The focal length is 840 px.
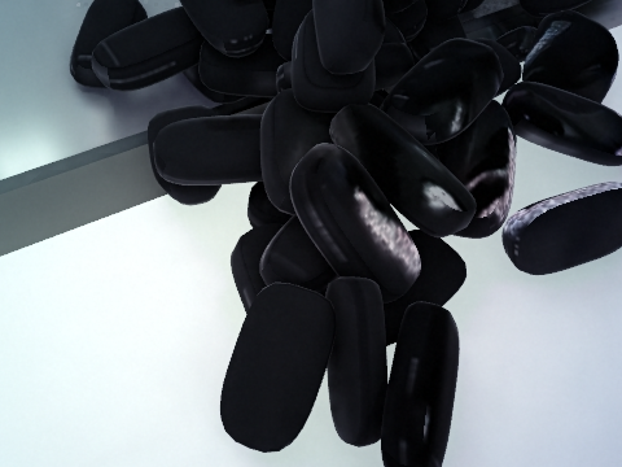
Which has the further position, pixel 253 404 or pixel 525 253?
pixel 525 253

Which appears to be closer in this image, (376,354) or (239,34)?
(376,354)

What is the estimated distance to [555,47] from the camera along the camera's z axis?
0.961 meters

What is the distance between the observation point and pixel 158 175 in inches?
33.83

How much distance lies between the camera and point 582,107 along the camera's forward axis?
2.994 ft

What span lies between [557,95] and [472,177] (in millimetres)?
170

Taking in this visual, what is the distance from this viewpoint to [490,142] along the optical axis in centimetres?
84.2

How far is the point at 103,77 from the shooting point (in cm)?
93.2

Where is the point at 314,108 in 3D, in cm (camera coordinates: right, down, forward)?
(0.3, -11.8, 79.6)

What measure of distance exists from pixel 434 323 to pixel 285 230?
0.528ft

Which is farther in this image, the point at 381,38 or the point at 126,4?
the point at 126,4

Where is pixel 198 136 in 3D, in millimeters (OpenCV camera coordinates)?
(-111, -95, 826)

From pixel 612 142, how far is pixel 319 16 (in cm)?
33.8

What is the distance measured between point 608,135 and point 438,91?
0.211 meters

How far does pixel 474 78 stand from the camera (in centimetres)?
83.6

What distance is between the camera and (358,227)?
0.726m

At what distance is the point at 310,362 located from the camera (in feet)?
2.349
